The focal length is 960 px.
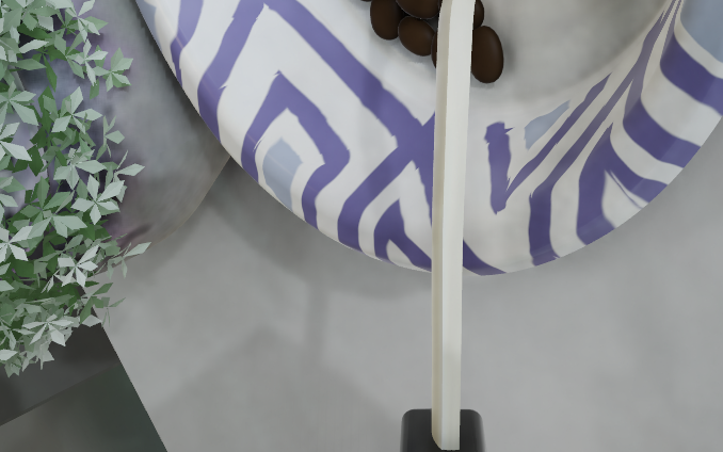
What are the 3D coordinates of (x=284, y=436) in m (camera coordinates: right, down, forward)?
(-0.024, 0.065, 0.303)

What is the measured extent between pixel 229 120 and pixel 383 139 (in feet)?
0.11

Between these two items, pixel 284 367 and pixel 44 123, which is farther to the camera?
pixel 284 367

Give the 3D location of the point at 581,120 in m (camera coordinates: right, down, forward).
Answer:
(0.037, -0.017, 0.157)

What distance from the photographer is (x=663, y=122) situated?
129 mm

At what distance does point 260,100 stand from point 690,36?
4.07 inches

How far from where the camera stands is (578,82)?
0.17 m

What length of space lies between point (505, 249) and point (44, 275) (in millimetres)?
108

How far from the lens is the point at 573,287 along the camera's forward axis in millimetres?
199

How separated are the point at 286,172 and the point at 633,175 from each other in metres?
0.08

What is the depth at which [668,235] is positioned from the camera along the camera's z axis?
0.583 feet

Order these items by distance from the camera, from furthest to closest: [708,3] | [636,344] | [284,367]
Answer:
[284,367] → [636,344] → [708,3]

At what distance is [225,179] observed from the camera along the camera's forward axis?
0.28 m

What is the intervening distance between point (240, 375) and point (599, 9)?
0.18m

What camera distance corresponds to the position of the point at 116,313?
357 millimetres

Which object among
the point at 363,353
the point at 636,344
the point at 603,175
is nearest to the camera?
the point at 603,175

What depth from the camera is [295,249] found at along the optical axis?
265 mm

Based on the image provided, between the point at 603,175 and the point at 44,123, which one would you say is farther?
the point at 44,123

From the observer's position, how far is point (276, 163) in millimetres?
196

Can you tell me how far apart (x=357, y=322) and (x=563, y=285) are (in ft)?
0.23

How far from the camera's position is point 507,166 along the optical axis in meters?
0.17

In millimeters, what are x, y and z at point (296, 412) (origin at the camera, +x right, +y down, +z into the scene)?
(-19, 56, 293)

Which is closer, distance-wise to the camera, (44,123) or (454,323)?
(454,323)
